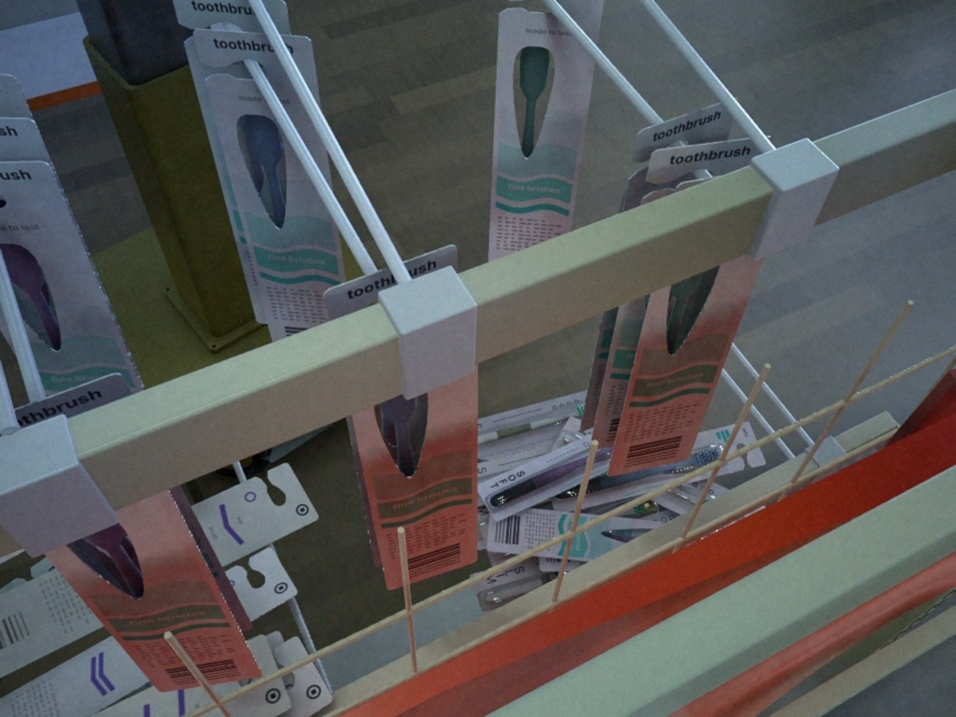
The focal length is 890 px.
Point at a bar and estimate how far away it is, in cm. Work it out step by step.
Pixel: (231, 428)
Edges: (84, 467), (399, 350)
Size in pixels = sqrt((399 - 84)^2 + (467 - 350)^2) = 336 px
Physical size: about 9.7 cm
Depth = focal length * physical size / size in pixels = 890 * 9.7 / 336 = 25.7 cm
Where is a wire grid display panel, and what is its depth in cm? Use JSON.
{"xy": [176, 646], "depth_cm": 22.6}
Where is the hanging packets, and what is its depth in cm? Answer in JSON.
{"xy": [698, 351], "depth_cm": 44.9}
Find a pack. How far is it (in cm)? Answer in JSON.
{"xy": [239, 523], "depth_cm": 63.8}
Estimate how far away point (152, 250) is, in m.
1.658
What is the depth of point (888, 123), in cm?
33.9
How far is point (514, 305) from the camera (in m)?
0.293
